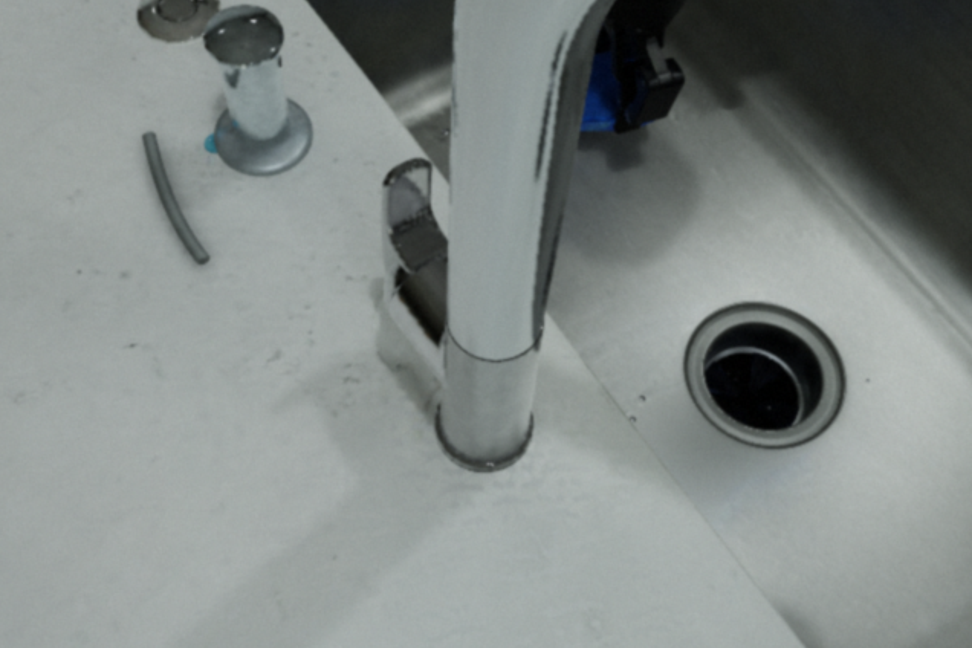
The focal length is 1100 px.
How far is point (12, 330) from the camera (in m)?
0.55
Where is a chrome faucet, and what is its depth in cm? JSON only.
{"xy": [477, 392], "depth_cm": 44.8}
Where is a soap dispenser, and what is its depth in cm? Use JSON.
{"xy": [234, 48], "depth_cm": 52.1}
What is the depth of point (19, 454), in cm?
51.8
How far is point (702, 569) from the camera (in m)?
0.51
